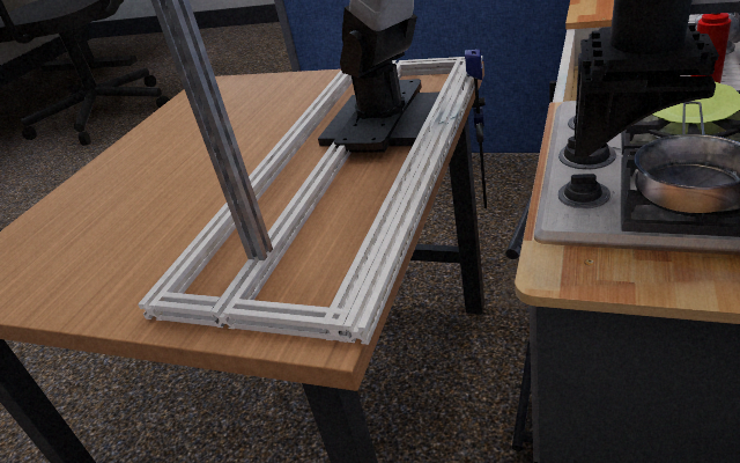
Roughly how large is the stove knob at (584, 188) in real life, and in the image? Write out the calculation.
True size ≈ 3.3 cm
Edge pixels: (565, 188), (600, 188)
Apparent size = 600 - 565 = 35 px
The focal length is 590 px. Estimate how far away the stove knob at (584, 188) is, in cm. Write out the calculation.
Depth = focal length · true size / apparent size = 590 · 3.3 / 35 = 55.6 cm
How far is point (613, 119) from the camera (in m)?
0.519
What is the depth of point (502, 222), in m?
1.491
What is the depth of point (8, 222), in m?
1.972
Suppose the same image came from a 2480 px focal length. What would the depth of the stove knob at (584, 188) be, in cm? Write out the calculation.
Depth = focal length · true size / apparent size = 2480 · 3.3 / 35 = 233.8 cm
